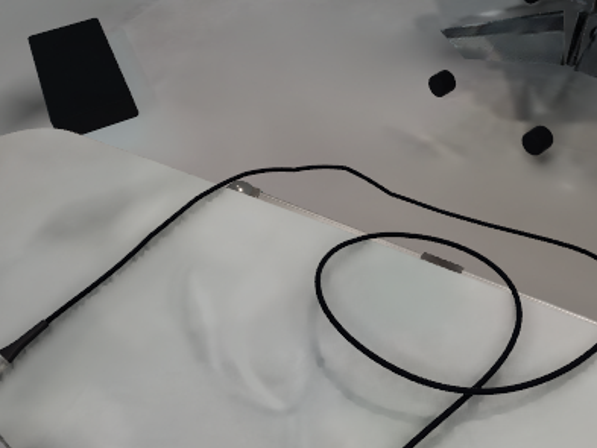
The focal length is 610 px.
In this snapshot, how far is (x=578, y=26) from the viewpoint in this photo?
4.150 feet

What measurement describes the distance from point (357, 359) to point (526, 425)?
8.2 cm

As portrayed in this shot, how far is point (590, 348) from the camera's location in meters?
0.27

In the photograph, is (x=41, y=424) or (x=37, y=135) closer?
(x=41, y=424)

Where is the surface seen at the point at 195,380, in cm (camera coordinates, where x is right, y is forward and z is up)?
(-4.8, 30.2, -7.4)

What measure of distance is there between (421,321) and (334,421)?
0.07 meters

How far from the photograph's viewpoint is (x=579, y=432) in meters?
0.26

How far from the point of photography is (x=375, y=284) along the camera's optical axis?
322mm

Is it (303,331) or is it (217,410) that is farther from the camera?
(303,331)

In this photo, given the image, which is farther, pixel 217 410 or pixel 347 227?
pixel 347 227

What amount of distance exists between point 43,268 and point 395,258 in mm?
197

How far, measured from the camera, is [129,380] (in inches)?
12.12

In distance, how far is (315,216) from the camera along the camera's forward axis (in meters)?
0.61

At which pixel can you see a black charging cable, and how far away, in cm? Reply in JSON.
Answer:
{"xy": [470, 394], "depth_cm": 25.9}

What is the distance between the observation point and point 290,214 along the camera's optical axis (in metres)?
0.36

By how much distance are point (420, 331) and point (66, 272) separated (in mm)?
199

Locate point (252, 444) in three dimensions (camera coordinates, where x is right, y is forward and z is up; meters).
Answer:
(-0.019, 0.277, -0.097)

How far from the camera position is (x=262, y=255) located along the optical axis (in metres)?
0.35
